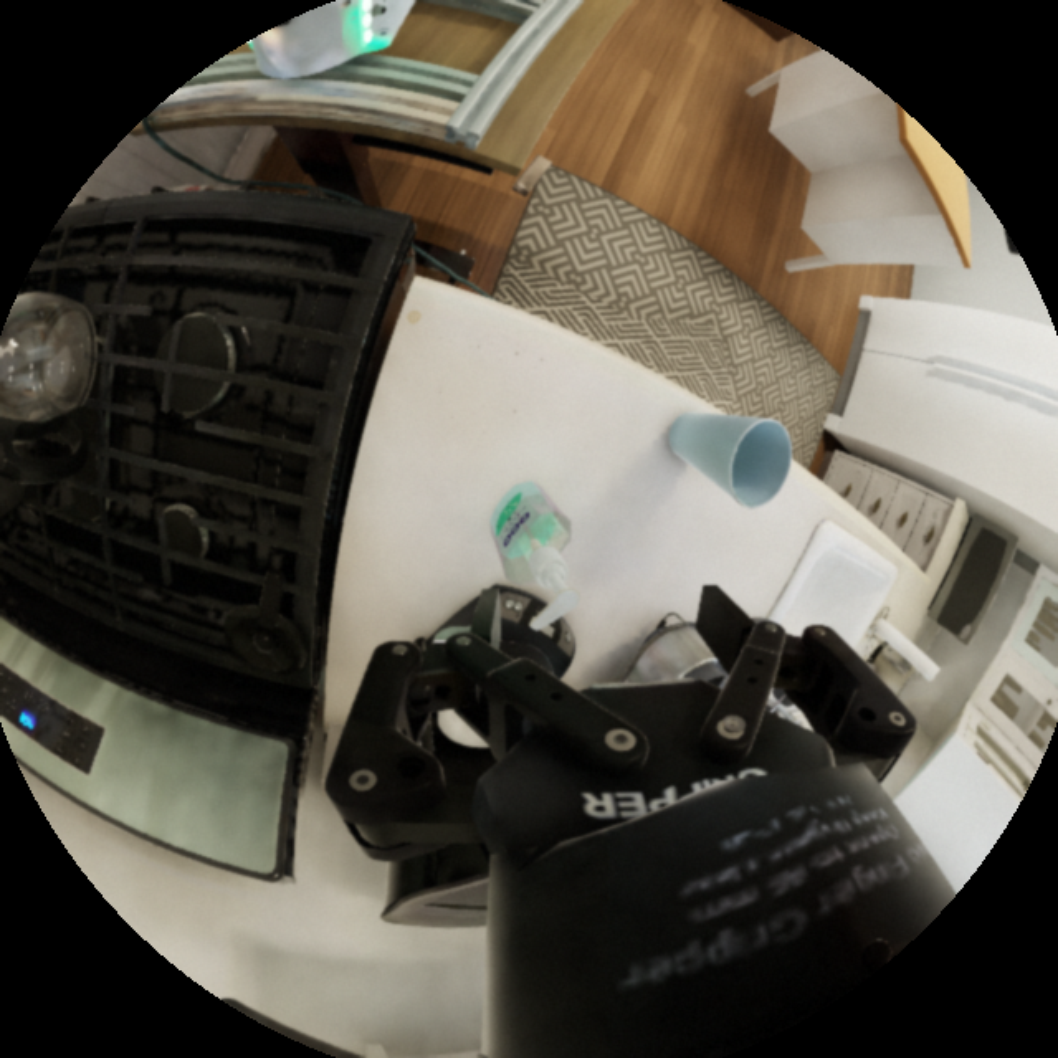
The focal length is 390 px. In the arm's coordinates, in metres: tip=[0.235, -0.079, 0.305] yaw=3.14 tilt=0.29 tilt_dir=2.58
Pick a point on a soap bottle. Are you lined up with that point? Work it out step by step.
Soap bottle: pixel (538, 521)
Going straight down, the gripper lands at: (501, 457)
Gap right in the picture ≈ 0.012 m
Gap up in the picture ≈ -0.030 m
Picture right, in the arm's axes = (cos(yaw), sin(yaw)) = (cos(3.14), sin(3.14)) = (-1.000, 0.002)
Picture up, in the arm's axes = (-sin(yaw), cos(yaw)) = (-0.002, -1.000)
Move = gap right × picture right + gap up × picture up = 0.012 × (-1.000, 0.002) + (-0.030) × (-0.002, -1.000) = (-0.012, 0.030) m
Target = tip + move = (0.235, -0.079) + (-0.012, 0.030) = (0.223, -0.049) m
Length of the move = √((-0.012)² + 0.030²) = 0.032 m
Lined up (within 0.02 m)? 0.032 ≥ 0.02, so no
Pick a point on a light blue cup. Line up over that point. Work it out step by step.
Light blue cup: pixel (756, 458)
Going straight down, the gripper lands at: (501, 457)
Gap right in the picture ≈ 0.259 m
Gap up in the picture ≈ 0.014 m
Picture right, in the arm's axes = (cos(yaw), sin(yaw)) = (cos(3.14), sin(3.14)) = (-1.000, 0.002)
Picture up, in the arm's axes = (-sin(yaw), cos(yaw)) = (-0.002, -1.000)
Move = gap right × picture right + gap up × picture up = 0.259 × (-1.000, 0.002) + 0.014 × (-0.002, -1.000) = (-0.259, -0.013) m
Target = tip + move = (0.235, -0.079) + (-0.259, -0.013) = (-0.024, -0.092) m
Length of the move = √((-0.259)² + (-0.013)²) = 0.259 m
Already lined up (within 0.02 m)? 0.259 ≥ 0.02, so no
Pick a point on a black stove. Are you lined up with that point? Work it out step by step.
Black stove: pixel (318, 485)
Going straight down, the gripper lands at: (501, 457)
Gap right in the picture ≈ -0.181 m
Gap up in the picture ≈ -0.002 m
Picture right, in the arm's axes = (cos(yaw), sin(yaw)) = (cos(3.14), sin(3.14)) = (-1.000, 0.002)
Picture up, in the arm's axes = (-sin(yaw), cos(yaw)) = (-0.002, -1.000)
Move = gap right × picture right + gap up × picture up = -0.181 × (-1.000, 0.002) + (-0.002) × (-0.002, -1.000) = (0.181, 0.002) m
Target = tip + move = (0.235, -0.079) + (0.181, 0.002) = (0.416, -0.077) m
Length of the move = √(0.181² + 0.002²) = 0.181 m
Lined up (within 0.02 m)? 0.181 ≥ 0.02, so no
